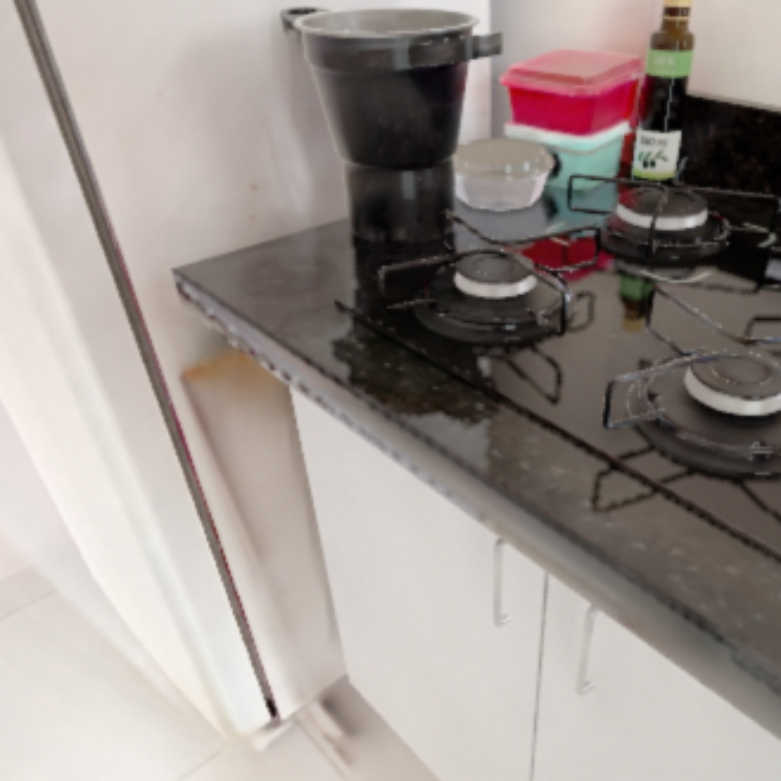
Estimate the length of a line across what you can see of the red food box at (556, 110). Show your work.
Actual size ~ 14.9 cm
Edge pixels: (513, 114), (633, 105)
Apparent size = sqrt((633 - 513)**2 + (114 - 105)**2) = 120 px
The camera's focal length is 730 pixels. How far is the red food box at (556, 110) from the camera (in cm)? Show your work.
Depth = focal length * actual size / apparent size = 730 * 14.9 / 120 = 90.6 cm
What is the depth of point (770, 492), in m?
0.447
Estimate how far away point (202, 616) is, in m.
1.063
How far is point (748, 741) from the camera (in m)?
0.521
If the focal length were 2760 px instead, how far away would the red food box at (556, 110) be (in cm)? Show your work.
Depth = focal length * actual size / apparent size = 2760 * 14.9 / 120 = 342.7 cm
